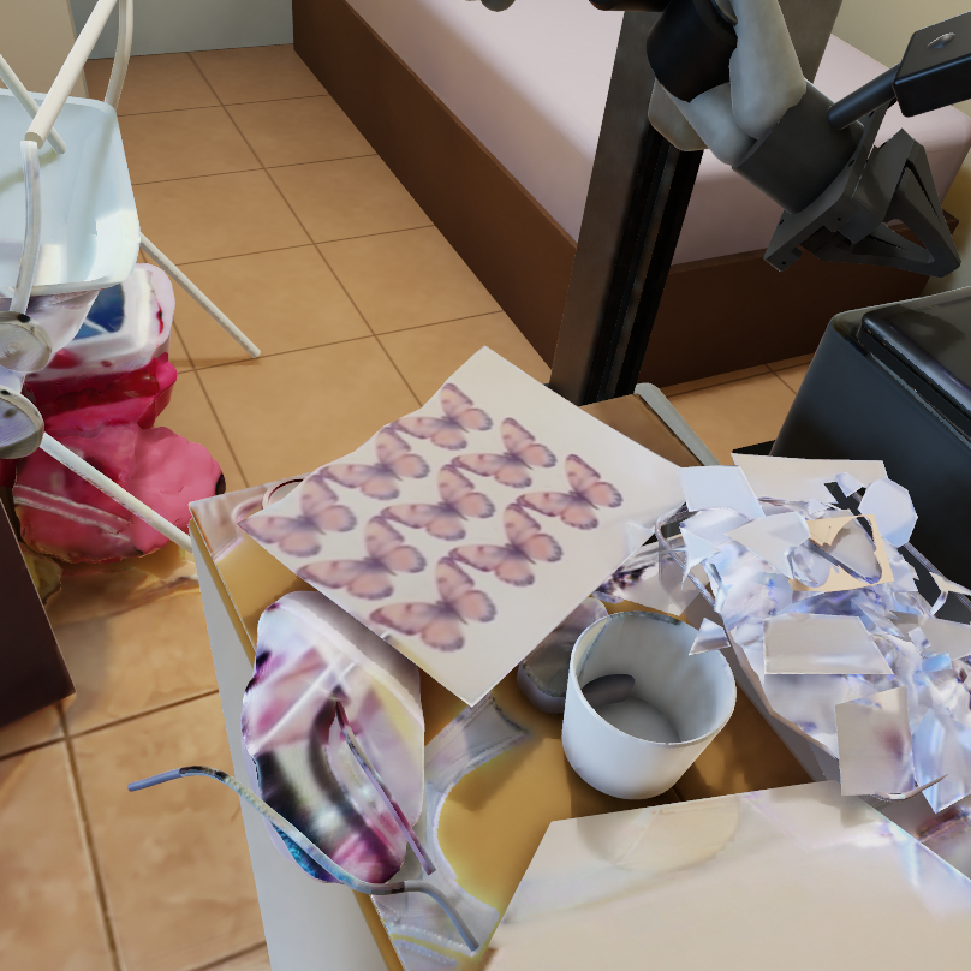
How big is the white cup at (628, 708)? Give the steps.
Physical size ≈ 8.5 cm
Edge pixels: (575, 770), (696, 629)
Apparent size = sqrt((696 - 575)^2 + (770 - 629)^2) = 186 px
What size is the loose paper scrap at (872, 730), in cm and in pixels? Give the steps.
Physical size ≈ 4.2 cm
Edge pixels: (870, 694), (878, 791)
Apparent size = sqrt((878 - 870)^2 + (791 - 694)^2) = 97 px
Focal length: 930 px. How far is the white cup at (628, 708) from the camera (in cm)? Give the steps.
Depth = focal length * physical size / apparent size = 930 * 8.5 / 186 = 42.5 cm
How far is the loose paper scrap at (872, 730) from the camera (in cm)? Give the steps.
Depth = focal length * physical size / apparent size = 930 * 4.2 / 97 = 40.3 cm
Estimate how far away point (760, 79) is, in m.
0.501
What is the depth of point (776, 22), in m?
0.495
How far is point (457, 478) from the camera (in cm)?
51.1
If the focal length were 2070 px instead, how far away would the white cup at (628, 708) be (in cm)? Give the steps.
Depth = focal length * physical size / apparent size = 2070 * 8.5 / 186 = 94.6 cm
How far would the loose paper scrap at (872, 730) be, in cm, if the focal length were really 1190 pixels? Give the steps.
Depth = focal length * physical size / apparent size = 1190 * 4.2 / 97 = 51.5 cm
